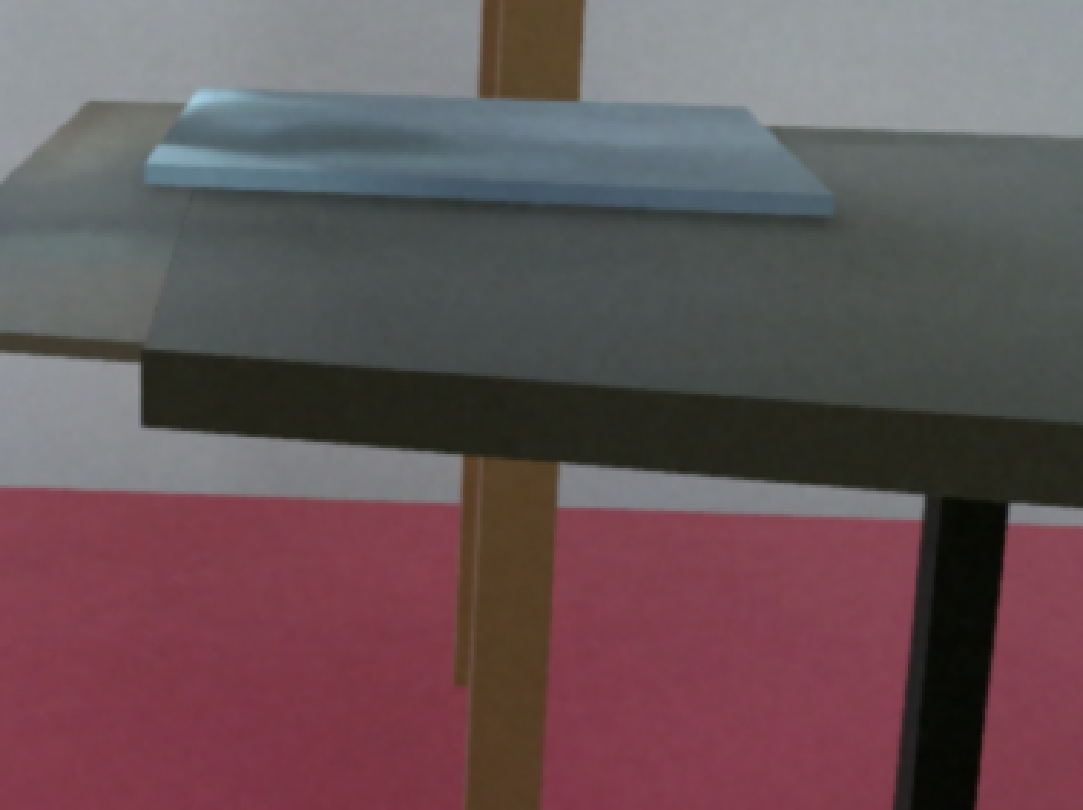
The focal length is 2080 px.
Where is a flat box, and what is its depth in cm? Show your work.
Position in the image: (354, 124)
Endpoints: (166, 132), (800, 162)
Size in pixels = √((800 − 166)² + (162 − 132)²) = 635 px
Physical size ≈ 23.3 cm
Depth = focal length × physical size ÷ size in pixels = 2080 × 23.3 ÷ 635 = 76.3 cm
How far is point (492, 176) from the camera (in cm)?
69.9
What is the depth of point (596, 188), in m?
0.689
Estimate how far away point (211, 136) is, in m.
0.770
